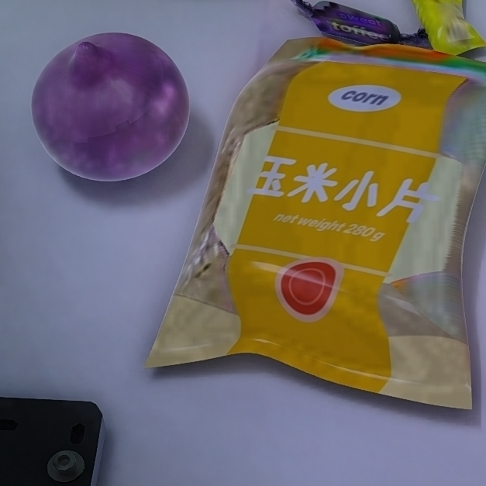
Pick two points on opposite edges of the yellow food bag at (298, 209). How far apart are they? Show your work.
Real size ≈ 12.7 cm
Opposite edges: (204, 197), (466, 231)
Size in the image = √((466 − 204)² + (231 − 197)²) = 264 px
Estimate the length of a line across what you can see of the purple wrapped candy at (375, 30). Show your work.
Real size ≈ 7.7 cm
Opposite edges: (300, 10), (431, 45)
Size in the image = √((431 − 300)² + (45 − 10)²) = 136 px
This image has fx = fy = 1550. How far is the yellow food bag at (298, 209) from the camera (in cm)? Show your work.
Distance from the camera = focal length × real size ÷ size in the image = 1550 × 12.7 ÷ 264 = 74.6 cm
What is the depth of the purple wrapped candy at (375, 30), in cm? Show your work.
Distance from the camera = focal length × real size ÷ size in the image = 1550 × 7.7 ÷ 136 = 87.8 cm
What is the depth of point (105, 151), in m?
0.750
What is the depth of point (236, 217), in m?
0.728
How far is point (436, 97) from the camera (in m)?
0.772
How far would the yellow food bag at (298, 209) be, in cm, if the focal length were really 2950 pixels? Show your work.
Distance from the camera = focal length × real size ÷ size in the image = 2950 × 12.7 ÷ 264 = 141.9 cm
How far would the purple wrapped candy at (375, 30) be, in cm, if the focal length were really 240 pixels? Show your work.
Distance from the camera = focal length × real size ÷ size in the image = 240 × 7.7 ÷ 136 = 13.6 cm
